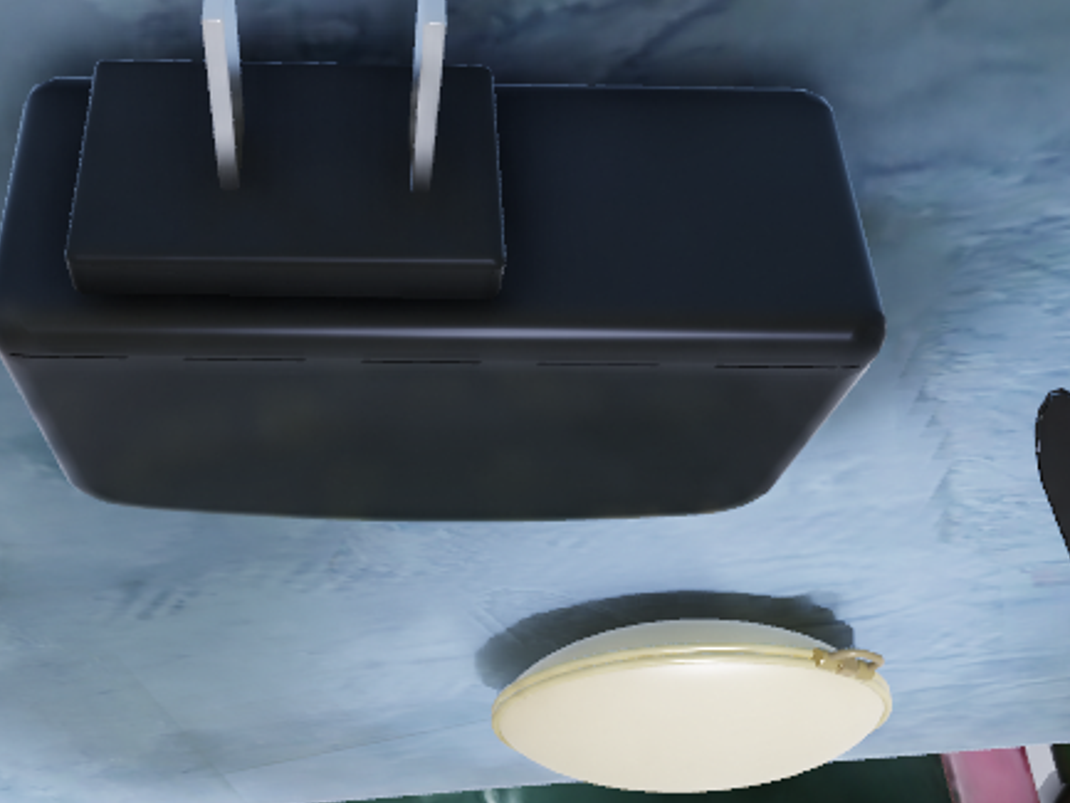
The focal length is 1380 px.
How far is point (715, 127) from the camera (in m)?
0.100
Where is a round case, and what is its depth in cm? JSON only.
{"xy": [705, 705], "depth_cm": 18.1}
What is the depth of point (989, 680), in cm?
22.2
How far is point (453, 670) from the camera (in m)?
0.219
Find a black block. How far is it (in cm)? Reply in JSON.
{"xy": [502, 317], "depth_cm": 9.1}
